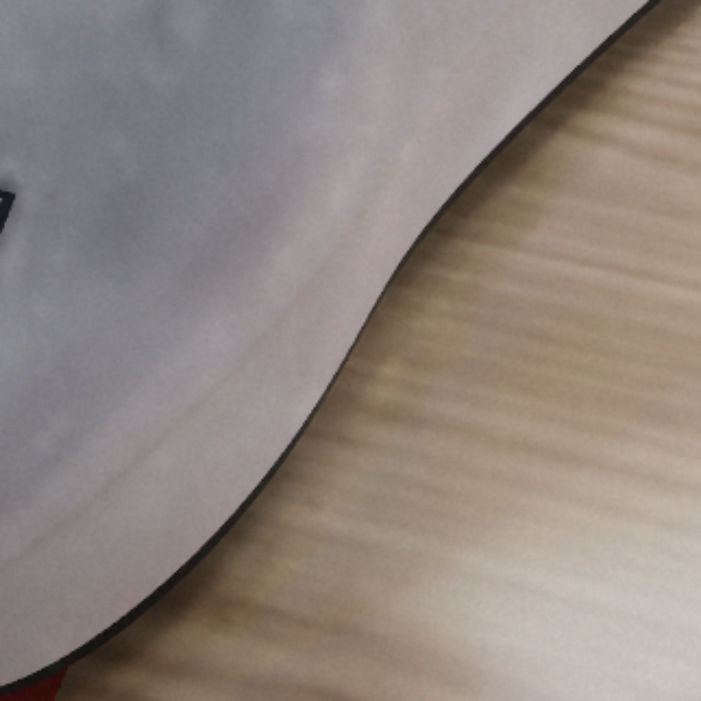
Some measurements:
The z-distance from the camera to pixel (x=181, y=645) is 7 in.
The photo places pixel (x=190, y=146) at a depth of 5 in.
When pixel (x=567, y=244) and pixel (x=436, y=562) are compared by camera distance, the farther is pixel (x=567, y=244).
